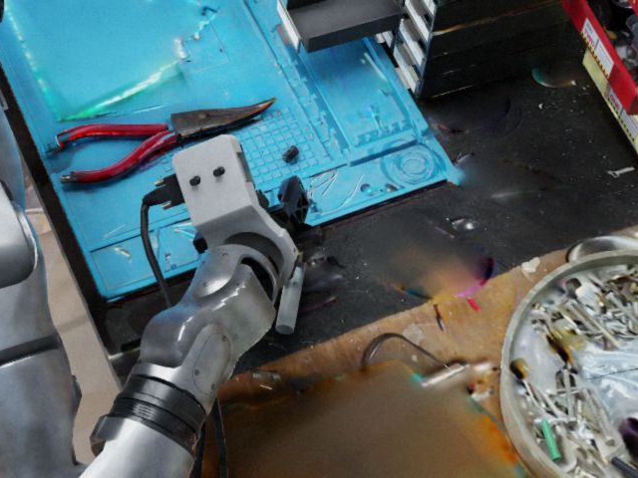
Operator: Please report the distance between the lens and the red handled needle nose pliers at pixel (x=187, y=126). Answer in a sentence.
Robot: I'd estimate 5 ft.
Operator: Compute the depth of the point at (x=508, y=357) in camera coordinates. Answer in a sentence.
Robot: It's roughly 4 ft from the lens.
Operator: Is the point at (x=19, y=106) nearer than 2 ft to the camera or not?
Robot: no
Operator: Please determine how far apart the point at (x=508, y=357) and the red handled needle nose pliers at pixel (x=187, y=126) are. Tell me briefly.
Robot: Approximately 1 ft.
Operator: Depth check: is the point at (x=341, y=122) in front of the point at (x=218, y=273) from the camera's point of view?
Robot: no
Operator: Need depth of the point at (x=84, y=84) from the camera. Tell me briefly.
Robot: Estimated at 5 ft.
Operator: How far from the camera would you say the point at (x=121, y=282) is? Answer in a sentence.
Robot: The depth is 4 ft.
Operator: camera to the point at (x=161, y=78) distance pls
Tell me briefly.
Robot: 5 ft.
